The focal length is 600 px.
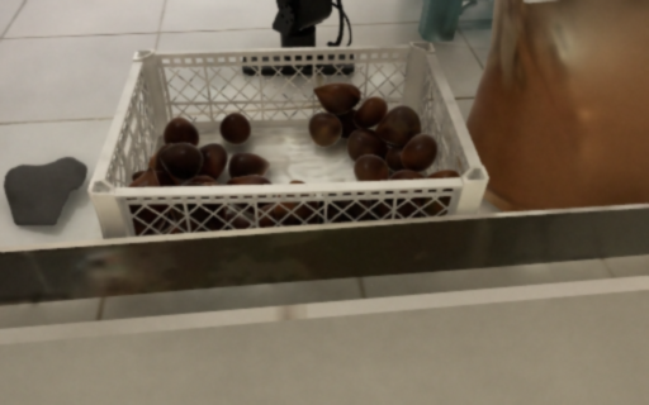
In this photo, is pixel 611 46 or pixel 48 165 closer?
pixel 611 46

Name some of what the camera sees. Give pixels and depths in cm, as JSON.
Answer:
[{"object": "white crate", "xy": [303, 153], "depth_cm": 87.6}, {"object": "gray slab", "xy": [32, 185], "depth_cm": 78.1}, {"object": "brown nut", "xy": [178, 155], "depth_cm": 75.6}]

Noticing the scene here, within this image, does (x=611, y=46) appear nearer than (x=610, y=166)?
Yes

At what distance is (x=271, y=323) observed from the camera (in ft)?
2.157

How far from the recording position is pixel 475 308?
0.676m

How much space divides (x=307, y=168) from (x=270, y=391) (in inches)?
13.72

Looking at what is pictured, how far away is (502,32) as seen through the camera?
27.92 inches

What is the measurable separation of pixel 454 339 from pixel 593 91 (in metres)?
0.310

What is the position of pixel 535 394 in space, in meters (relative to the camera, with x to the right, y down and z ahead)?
(0.210, 0.191, 0.596)

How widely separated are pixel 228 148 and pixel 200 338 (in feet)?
1.087

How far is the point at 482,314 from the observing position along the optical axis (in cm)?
66.9

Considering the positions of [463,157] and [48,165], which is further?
[48,165]

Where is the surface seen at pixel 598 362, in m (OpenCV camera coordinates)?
(0.287, 0.167, 0.624)

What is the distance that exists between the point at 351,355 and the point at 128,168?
1.134ft

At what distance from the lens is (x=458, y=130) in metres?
0.699

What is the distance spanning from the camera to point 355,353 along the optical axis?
2.064ft

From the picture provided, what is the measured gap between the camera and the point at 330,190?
622 millimetres

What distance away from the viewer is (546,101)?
0.690m
